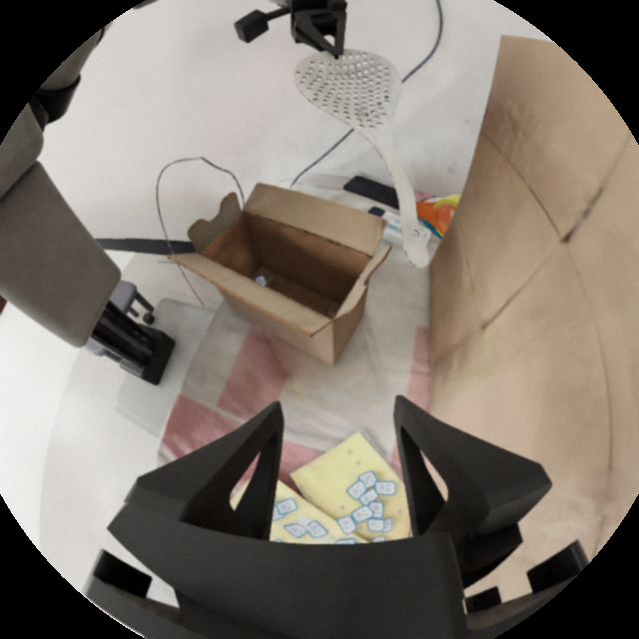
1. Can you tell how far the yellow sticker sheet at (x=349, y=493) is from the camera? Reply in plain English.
The camera is separated from the yellow sticker sheet at (x=349, y=493) by 277 mm.
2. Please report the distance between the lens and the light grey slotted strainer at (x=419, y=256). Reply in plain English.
The light grey slotted strainer at (x=419, y=256) appears at a camera distance of 196 mm.
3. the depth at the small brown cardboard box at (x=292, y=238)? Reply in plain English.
From the viewpoint of this photo, the small brown cardboard box at (x=292, y=238) is 338 mm away.
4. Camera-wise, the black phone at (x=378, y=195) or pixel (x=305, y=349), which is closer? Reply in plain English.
Weighing the black phone at (x=378, y=195) against pixel (x=305, y=349) for camera distance, the nearer is pixel (x=305, y=349).
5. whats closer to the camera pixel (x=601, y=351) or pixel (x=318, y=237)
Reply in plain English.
For pixel (x=601, y=351) versus pixel (x=318, y=237), closer to the camera is pixel (x=601, y=351).
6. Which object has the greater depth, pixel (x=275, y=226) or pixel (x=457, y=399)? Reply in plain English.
Depth comparison of pixel (x=275, y=226) and pixel (x=457, y=399): the farther is pixel (x=275, y=226).
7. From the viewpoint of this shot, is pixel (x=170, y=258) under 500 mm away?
Yes.
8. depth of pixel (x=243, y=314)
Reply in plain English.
Pixel (x=243, y=314) lies at roughly 408 mm from the camera.
